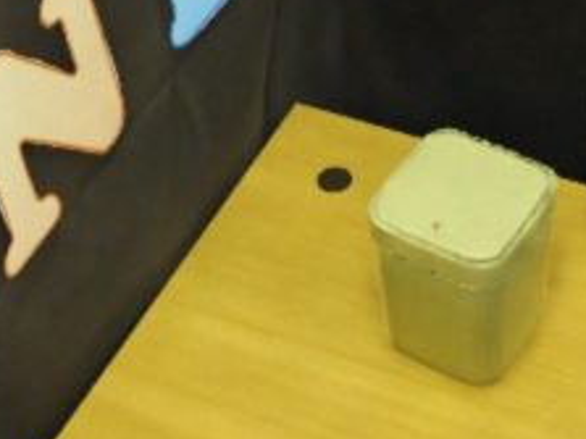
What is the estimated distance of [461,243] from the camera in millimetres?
1828

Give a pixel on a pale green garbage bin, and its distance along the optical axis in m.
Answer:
(469,295), 1.860 m

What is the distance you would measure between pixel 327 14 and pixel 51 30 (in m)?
0.885

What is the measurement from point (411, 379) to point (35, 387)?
52.8 centimetres

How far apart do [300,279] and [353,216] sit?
5.96 inches

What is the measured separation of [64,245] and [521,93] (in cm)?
112.9

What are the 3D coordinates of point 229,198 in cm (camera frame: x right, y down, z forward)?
(-10.3, -3.6, 233.3)

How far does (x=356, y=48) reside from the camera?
2695 millimetres

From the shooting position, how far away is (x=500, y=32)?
102.54 inches

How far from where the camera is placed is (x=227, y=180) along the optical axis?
232.5cm

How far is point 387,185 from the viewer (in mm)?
1922

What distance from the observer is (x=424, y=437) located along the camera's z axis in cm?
198.2

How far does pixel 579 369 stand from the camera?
2028mm

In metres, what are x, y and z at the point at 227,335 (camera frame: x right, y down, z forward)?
(-0.097, 0.174, 2.144)

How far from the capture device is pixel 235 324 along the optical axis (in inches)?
84.86
